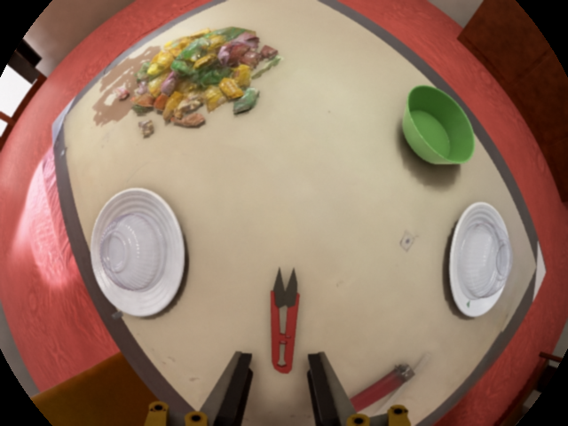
Prompt: Which one is closer up, the green plastic bowl at 438,122 or the glue stick at 404,387? Answer in a sentence.
Response: Looking at the green plastic bowl at 438,122 and the glue stick at 404,387, what sits nearer the lens is the glue stick.

Prompt: Camera-to-yellow wrapped sweet at 214,39 range? Use cm. A rough figure will do. Answer in a sentence.
Response: The yellow wrapped sweet at 214,39 appears at a camera distance of 21 cm.

Prompt: How big is the depth gap between the clear plastic container at 115,249 and point 212,406? Use cm. A rough figure will do. Answer in a sentence.
Response: The depth gap between point 212,406 and the farther clear plastic container at 115,249 is 8 cm.

Prompt: Which one's further back, point 313,408 or point 98,240? Answer in a sentence.
Response: Of the pair point 313,408 and point 98,240, the one farther out is point 98,240.

Prompt: Camera-wise, point 250,76 or point 151,291, which is closer? Answer in a sentence.
Response: Point 250,76 and point 151,291 differ in depth, and the closer of them is point 151,291.

Prompt: From the camera, how far is the white plate at 474,308? Use cm. A rough figure will do. Answer in a sentence.
Response: The distance between the lens and the white plate at 474,308 is 16 cm.

Prompt: Which is farther away in this picture, point 232,42 or the red handled snips at 289,336? Answer in a sentence.
Response: Of point 232,42 and the red handled snips at 289,336, the one farther from the camera is point 232,42.

